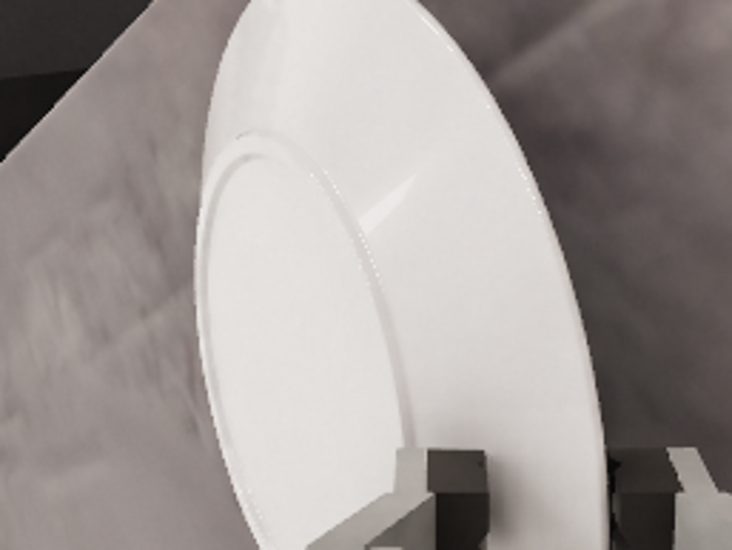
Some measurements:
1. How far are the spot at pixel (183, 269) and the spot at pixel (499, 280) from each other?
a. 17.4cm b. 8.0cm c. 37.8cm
a
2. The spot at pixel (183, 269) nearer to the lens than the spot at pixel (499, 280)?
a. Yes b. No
b
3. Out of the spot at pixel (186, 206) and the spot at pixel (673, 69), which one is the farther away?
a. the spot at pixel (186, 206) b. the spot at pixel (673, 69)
a
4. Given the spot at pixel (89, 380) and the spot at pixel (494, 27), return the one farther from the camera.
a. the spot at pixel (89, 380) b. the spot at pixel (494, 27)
a
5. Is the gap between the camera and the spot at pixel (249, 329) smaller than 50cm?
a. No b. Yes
b
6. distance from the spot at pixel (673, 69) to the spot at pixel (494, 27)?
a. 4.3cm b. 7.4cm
a
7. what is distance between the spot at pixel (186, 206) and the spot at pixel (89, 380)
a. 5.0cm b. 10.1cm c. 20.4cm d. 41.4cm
b
